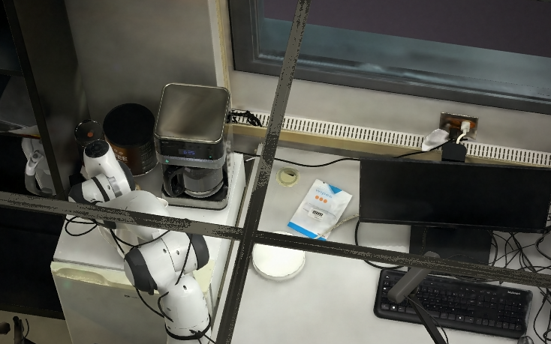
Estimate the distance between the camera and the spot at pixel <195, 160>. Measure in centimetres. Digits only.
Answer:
448
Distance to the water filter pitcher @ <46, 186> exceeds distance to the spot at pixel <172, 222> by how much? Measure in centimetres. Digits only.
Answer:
225
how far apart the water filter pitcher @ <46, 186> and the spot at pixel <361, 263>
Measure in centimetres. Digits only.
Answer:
101
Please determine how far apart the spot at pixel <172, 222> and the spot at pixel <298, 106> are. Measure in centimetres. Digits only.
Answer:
226
